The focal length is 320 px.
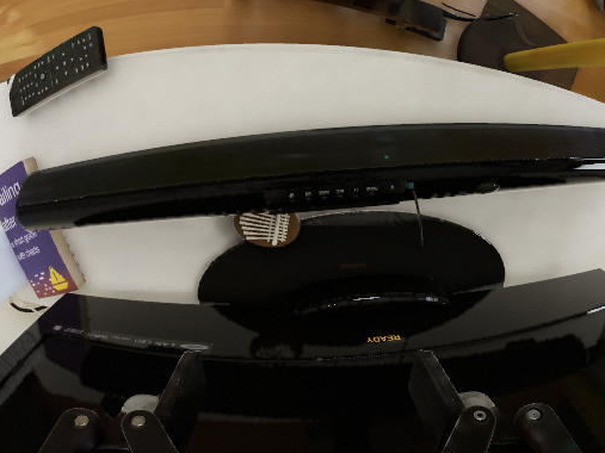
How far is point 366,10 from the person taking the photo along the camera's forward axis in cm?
70.5

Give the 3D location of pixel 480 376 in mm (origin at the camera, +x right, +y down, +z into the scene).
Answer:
(149, 129, 221)

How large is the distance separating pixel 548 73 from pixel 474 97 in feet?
3.201

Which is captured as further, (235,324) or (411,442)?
(235,324)

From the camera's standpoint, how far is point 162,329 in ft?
0.964

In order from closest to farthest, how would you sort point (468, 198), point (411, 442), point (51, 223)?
point (411, 442) < point (51, 223) < point (468, 198)

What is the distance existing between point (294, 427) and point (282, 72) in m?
0.315

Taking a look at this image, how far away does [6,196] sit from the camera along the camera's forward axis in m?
0.305

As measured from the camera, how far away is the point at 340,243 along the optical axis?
1.149 ft

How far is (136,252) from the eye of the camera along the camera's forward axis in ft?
1.194

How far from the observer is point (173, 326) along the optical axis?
0.301m

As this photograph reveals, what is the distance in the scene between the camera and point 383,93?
0.999 ft

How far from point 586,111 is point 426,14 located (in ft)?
1.914

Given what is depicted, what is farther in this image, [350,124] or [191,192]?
[350,124]

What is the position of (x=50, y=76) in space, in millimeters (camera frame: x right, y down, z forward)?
(-292, -167, 258)

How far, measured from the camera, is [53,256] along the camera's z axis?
33.8 centimetres

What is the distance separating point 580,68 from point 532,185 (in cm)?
118.9
